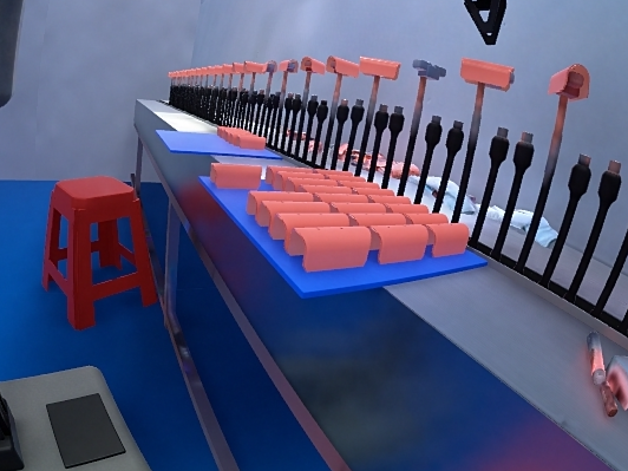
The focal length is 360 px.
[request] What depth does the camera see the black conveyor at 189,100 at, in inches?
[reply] Approximately 70.4 inches
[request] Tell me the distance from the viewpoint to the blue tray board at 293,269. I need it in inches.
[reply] Approximately 11.7 inches
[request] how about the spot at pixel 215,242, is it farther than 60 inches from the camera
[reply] Nope
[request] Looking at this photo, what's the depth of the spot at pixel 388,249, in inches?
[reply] Approximately 13.4 inches
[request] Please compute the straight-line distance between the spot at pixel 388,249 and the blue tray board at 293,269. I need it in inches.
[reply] Approximately 4.0 inches
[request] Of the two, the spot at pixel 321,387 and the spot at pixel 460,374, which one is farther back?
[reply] The spot at pixel 321,387
